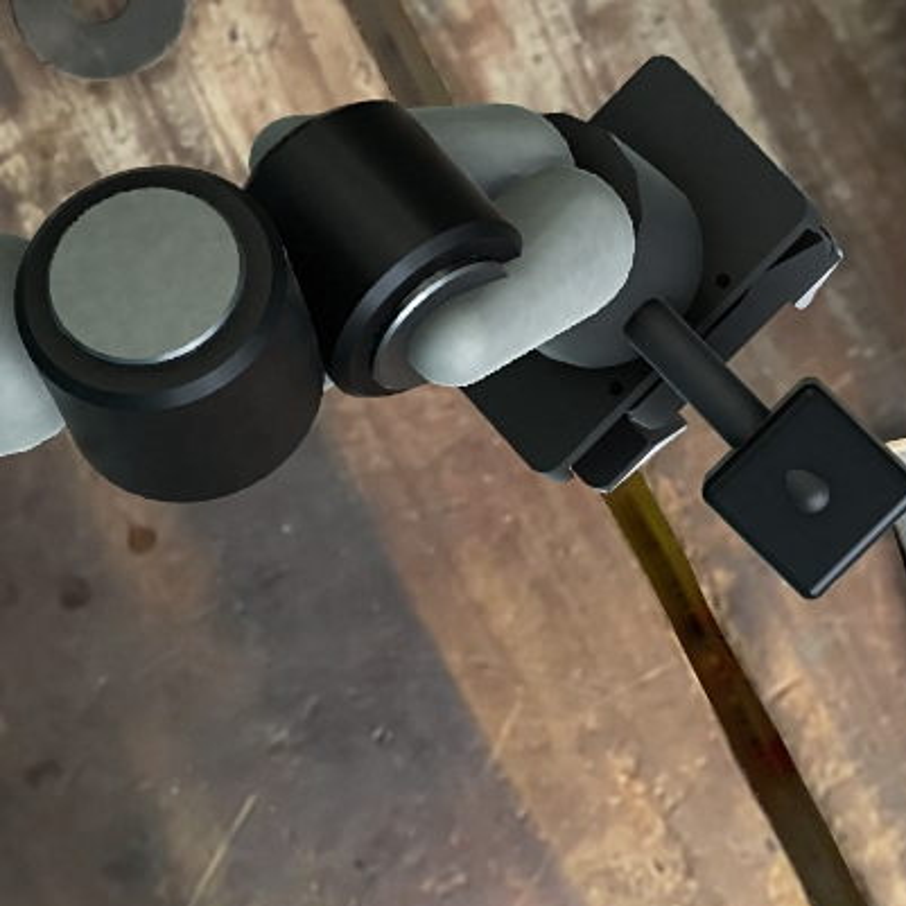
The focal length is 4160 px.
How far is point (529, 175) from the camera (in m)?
1.040
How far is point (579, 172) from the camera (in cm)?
104.1
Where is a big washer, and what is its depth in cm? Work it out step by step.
Location: (100, 55)
Opposite edges: (25, 40), (175, 40)
Size in pixels = 175 - 25 = 150 px
True size ≈ 4.6 cm
Distance = focal length · true size / size in pixels = 4160 · 4.6 / 150 = 127.6 cm
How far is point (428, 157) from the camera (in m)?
1.002
